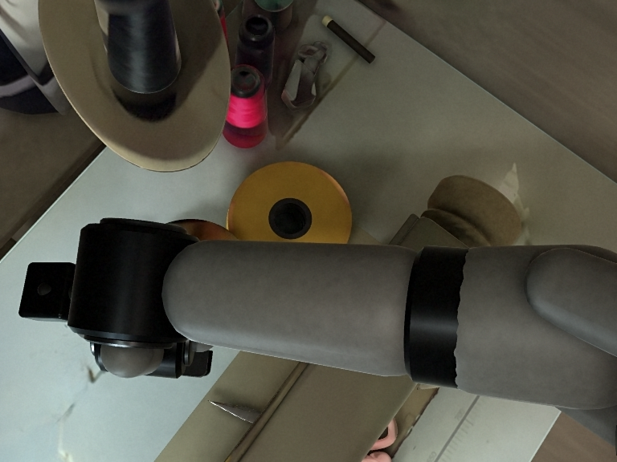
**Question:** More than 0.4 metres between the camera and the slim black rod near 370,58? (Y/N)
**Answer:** Y

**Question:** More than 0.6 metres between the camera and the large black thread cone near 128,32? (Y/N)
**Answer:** N

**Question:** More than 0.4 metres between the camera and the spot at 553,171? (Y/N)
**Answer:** Y

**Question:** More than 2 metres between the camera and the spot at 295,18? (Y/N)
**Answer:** N

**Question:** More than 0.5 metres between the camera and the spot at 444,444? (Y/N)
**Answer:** Y

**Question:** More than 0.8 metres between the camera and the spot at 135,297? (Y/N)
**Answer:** N

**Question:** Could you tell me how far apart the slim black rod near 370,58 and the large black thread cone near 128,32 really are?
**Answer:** 0.404 metres

